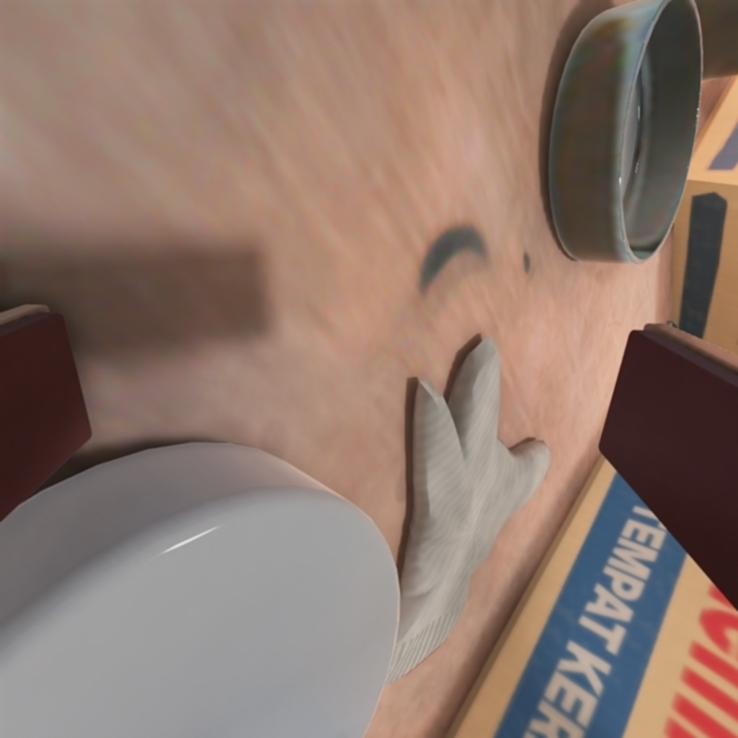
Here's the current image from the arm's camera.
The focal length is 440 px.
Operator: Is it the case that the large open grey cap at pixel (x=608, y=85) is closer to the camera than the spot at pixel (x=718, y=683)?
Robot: Yep
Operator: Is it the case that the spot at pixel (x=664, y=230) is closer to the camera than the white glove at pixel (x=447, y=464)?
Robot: Nope
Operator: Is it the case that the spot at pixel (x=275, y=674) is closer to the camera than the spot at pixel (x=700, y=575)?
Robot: Yep
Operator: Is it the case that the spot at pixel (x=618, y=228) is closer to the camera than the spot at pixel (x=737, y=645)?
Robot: Yep
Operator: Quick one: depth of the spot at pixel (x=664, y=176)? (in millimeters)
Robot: 261 mm
